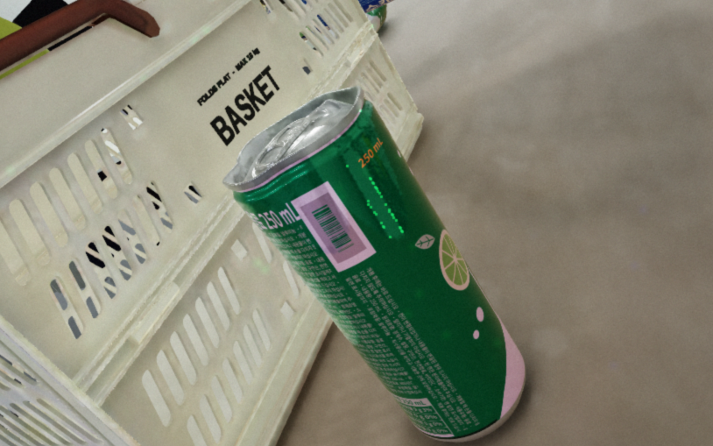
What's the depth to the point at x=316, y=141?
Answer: about 17.4 centimetres
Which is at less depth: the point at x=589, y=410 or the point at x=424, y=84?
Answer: the point at x=589, y=410
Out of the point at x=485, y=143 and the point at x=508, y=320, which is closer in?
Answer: the point at x=508, y=320
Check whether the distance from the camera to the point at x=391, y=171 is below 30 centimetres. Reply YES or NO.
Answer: YES
